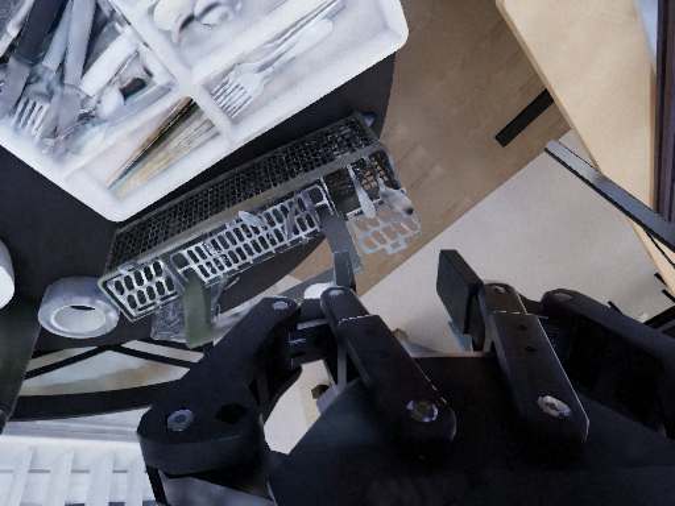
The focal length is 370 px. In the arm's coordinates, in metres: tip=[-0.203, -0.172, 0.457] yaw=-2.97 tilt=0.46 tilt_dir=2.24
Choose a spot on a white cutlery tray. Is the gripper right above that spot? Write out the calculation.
White cutlery tray: pixel (253, 28)
Going straight down, the gripper lands at: (264, 18)
Gap right in the picture ~ -0.016 m
Gap up in the picture ~ -0.008 m
Picture right, in the arm's axes = (cos(yaw), sin(yaw)) = (cos(-2.97), sin(-2.97)) = (-0.985, -0.171)
Picture up, in the arm's axes = (-sin(yaw), cos(yaw)) = (0.171, -0.985)
Move = gap right * picture right + gap up * picture up = -0.016 * (-0.985, -0.171) + (-0.008) * (0.171, -0.985) = (0.014, 0.011) m
New position = tip + move = (-0.203, -0.172) + (0.014, 0.011) = (-0.189, -0.161) m
Distance to move = sqrt(0.014**2 + 0.011**2) = 0.018 m
Lined up (within 0.02 m)? 0.018 < 0.02, so yes
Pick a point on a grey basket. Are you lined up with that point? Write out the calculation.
Grey basket: pixel (195, 289)
Going straight down, the gripper lands at: (264, 18)
Gap right in the picture ~ -0.162 m
Gap up in the picture ~ -0.302 m
Picture right, in the arm's axes = (cos(yaw), sin(yaw)) = (cos(-2.97), sin(-2.97)) = (-0.985, -0.171)
Picture up, in the arm's axes = (-sin(yaw), cos(yaw)) = (0.171, -0.985)
Move = gap right * picture right + gap up * picture up = -0.162 * (-0.985, -0.171) + (-0.302) * (0.171, -0.985) = (0.108, 0.325) m
New position = tip + move = (-0.203, -0.172) + (0.108, 0.325) = (-0.095, 0.153) m
Distance to move = sqrt(0.108**2 + 0.325**2) = 0.342 m
Lined up (within 0.02 m)? 0.342 >= 0.02, so no
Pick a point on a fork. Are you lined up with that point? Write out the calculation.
Fork: pixel (257, 90)
Going straight down, the gripper lands at: (264, 18)
Gap right in the picture ~ -0.021 m
Gap up in the picture ~ -0.087 m
Picture right, in the arm's axes = (cos(yaw), sin(yaw)) = (cos(-2.97), sin(-2.97)) = (-0.985, -0.171)
Picture up, in the arm's axes = (-sin(yaw), cos(yaw)) = (0.171, -0.985)
Move = gap right * picture right + gap up * picture up = -0.021 * (-0.985, -0.171) + (-0.087) * (0.171, -0.985) = (0.006, 0.089) m
New position = tip + move = (-0.203, -0.172) + (0.006, 0.089) = (-0.197, -0.083) m
Distance to move = sqrt(0.006**2 + 0.089**2) = 0.089 m
Lined up (within 0.02 m)? 0.089 >= 0.02, so no
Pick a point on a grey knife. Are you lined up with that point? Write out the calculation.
Grey knife: pixel (81, 12)
Going straight down, the gripper lands at: (264, 18)
Gap right in the picture ~ -0.193 m
Gap up in the picture ~ 0.024 m
Picture right, in the arm's axes = (cos(yaw), sin(yaw)) = (cos(-2.97), sin(-2.97)) = (-0.985, -0.171)
Picture up, in the arm's axes = (-sin(yaw), cos(yaw)) = (0.171, -0.985)
Move = gap right * picture right + gap up * picture up = -0.193 * (-0.985, -0.171) + 0.024 * (0.171, -0.985) = (0.194, 0.009) m
New position = tip + move = (-0.203, -0.172) + (0.194, 0.009) = (-0.009, -0.163) m
Distance to move = sqrt(0.194**2 + 0.009**2) = 0.194 m
Lined up (within 0.02 m)? 0.194 >= 0.02, so no
